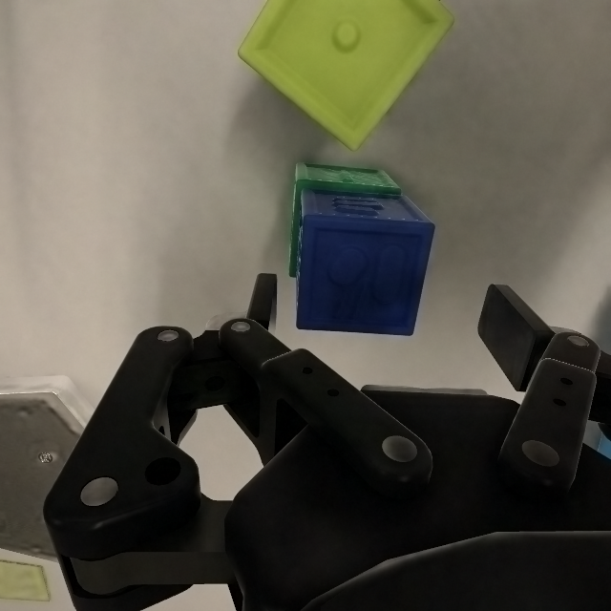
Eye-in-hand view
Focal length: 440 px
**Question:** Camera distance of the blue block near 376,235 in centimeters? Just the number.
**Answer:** 17.9

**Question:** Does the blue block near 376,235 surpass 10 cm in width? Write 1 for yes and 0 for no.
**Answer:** 0

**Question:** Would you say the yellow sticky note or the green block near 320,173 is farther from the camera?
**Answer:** yellow sticky note

